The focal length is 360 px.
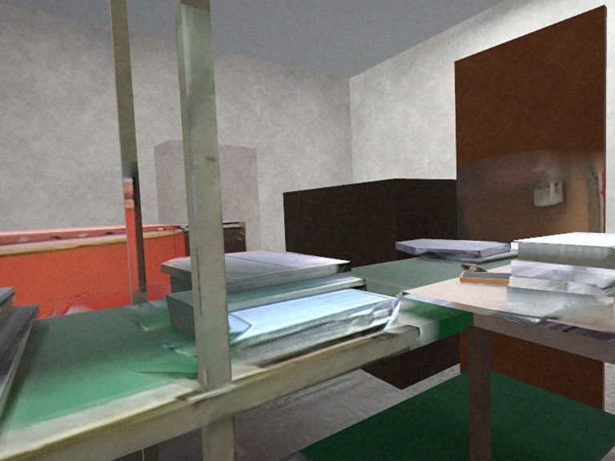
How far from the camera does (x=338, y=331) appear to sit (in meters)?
0.605

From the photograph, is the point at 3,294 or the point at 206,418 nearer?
the point at 206,418

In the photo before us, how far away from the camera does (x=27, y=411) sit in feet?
1.389

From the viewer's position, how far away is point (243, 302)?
0.642 metres

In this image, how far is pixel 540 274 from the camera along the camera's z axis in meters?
0.502

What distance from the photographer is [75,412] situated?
41.7 cm

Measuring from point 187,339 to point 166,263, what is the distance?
415 millimetres

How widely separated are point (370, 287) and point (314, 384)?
492 mm

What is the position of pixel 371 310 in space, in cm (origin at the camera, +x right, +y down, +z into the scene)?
(11.2, 14.0, 62.6)

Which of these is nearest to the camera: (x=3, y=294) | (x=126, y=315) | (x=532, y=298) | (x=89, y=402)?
(x=89, y=402)

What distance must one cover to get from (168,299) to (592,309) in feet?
2.282

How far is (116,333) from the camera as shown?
2.281 feet

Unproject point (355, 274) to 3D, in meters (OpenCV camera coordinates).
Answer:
(0.160, 0.146, 1.198)

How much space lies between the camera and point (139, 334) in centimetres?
68.0

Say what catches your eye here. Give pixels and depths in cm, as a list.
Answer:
- grey sheets (290, 267): 83.6 cm

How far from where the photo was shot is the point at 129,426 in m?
0.396

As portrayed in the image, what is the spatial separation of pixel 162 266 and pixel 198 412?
0.627 metres

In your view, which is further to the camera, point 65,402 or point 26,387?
point 26,387
